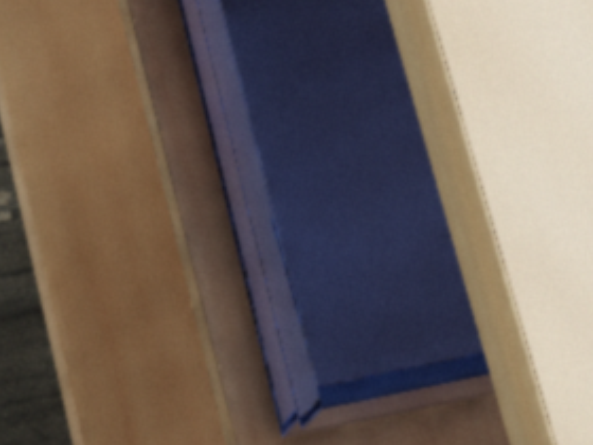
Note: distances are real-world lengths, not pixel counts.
Going straight from point (382, 441) to point (553, 397) covers 42 centimetres.
Relative to the camera, point (240, 34) sits at a depth of 64 centimetres.
Comparing point (255, 344) with point (109, 304), the object at greater depth is point (109, 304).
